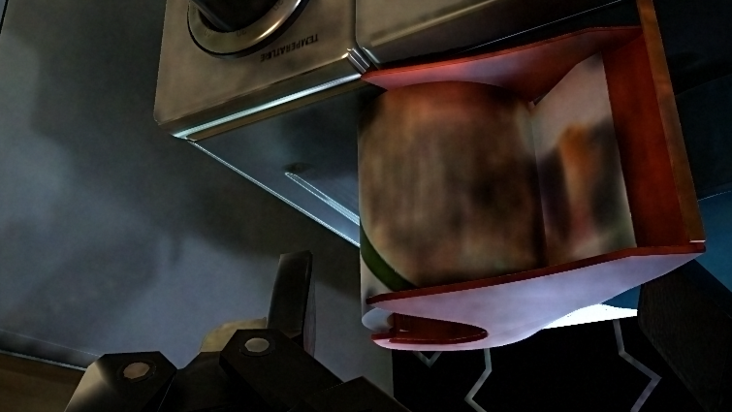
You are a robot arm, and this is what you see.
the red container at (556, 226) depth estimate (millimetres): 160
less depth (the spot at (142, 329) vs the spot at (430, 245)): spot at (430, 245)
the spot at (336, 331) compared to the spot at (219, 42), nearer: spot at (219, 42)
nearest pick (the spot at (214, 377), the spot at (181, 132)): spot at (214, 377)
